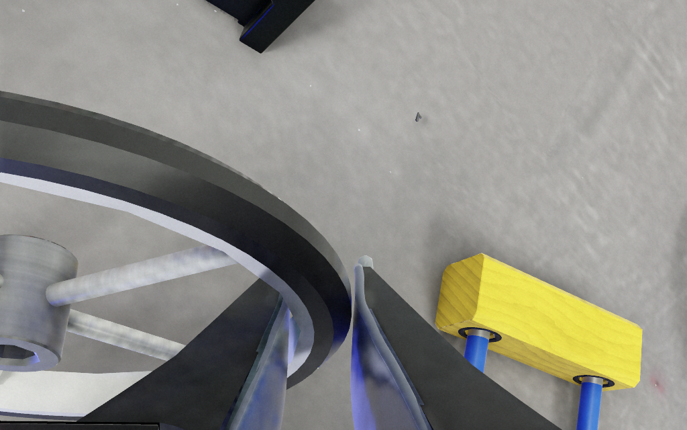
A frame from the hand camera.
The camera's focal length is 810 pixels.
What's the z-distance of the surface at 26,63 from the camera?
about 10.0 inches

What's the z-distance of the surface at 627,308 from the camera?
about 14.3 inches

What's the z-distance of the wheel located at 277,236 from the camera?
about 3.8 inches

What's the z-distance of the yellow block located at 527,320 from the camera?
about 11.6 inches

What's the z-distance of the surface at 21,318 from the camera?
about 4.5 inches

